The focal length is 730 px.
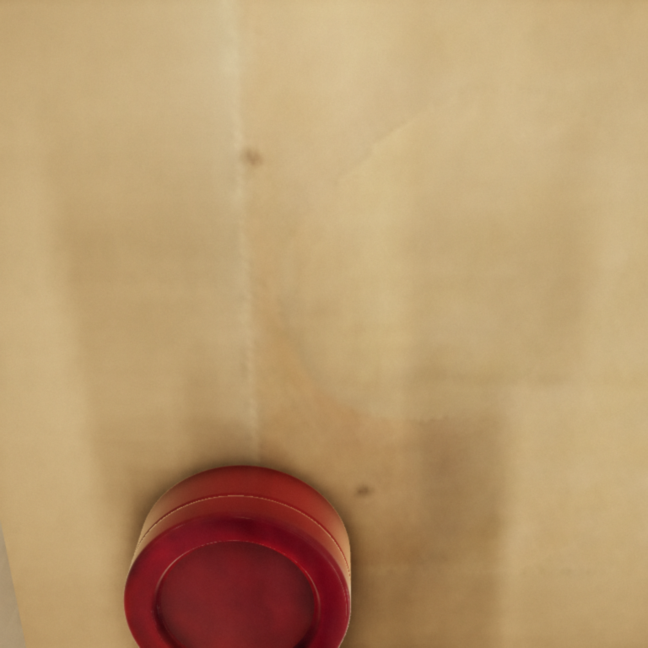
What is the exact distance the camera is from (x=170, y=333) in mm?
138

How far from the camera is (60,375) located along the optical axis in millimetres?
140

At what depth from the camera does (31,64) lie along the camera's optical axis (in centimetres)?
12.1

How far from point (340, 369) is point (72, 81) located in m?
0.069

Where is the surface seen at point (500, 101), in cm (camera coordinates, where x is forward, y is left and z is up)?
(12.3, -3.0, 3.8)

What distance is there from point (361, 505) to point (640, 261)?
0.072 m

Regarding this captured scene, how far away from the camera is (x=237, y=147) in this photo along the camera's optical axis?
4.95 inches

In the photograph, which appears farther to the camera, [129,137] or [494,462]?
[494,462]

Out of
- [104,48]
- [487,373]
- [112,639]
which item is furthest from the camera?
[112,639]

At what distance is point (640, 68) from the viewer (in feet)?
0.400

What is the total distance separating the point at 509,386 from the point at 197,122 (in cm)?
7.6

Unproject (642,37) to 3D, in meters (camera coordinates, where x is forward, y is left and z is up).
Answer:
(0.120, -0.052, 0.047)

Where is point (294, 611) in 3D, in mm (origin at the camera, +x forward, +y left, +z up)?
(142, 6, -56)

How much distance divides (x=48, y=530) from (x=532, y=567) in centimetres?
10.3

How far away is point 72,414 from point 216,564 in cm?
4.0

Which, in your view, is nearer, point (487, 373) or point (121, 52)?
point (121, 52)

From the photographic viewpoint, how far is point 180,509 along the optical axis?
138mm

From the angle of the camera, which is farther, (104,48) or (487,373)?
(487,373)

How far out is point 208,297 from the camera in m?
0.135

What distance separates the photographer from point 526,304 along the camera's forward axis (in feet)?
0.446

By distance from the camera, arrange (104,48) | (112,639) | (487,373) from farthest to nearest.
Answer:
(112,639)
(487,373)
(104,48)

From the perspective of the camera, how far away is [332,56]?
121mm

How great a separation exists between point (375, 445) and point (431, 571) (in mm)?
33
